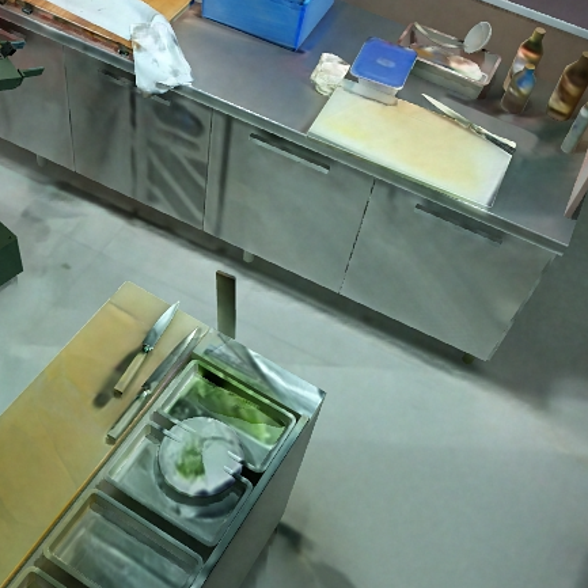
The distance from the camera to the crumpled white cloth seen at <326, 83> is 2.65m.
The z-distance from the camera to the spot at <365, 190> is 2.62m.
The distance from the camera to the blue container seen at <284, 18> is 2.67m.
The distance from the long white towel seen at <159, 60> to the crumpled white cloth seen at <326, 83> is 0.56m.
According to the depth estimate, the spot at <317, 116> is 2.59m from the camera.
